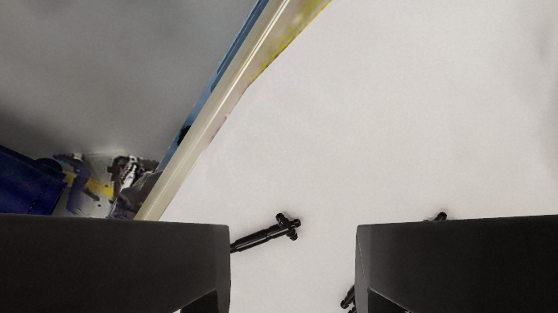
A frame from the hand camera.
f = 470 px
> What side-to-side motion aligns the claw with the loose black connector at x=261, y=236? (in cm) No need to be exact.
2cm left.
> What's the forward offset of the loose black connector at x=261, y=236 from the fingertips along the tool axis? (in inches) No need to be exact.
About 8in.
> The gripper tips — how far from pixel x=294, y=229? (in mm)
About 208mm.
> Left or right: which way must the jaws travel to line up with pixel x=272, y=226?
Left.
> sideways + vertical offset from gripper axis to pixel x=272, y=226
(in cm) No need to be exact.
1cm left; 7cm down.
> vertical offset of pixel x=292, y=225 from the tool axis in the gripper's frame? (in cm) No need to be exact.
7cm down.
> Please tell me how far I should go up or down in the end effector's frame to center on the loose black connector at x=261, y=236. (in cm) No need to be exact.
7cm down.
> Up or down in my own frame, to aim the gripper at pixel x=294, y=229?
Down.
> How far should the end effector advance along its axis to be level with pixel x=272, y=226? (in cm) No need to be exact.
About 20cm.
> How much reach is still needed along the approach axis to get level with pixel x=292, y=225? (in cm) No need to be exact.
About 19cm.
